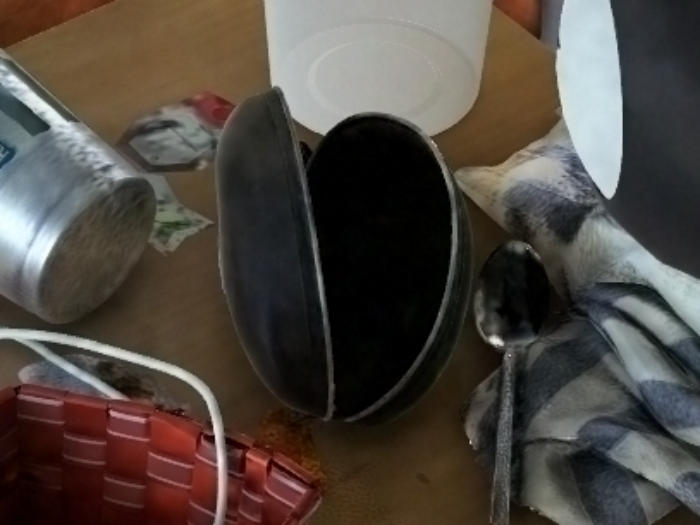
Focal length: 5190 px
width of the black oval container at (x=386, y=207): 0.1 meters
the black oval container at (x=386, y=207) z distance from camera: 2.1 meters
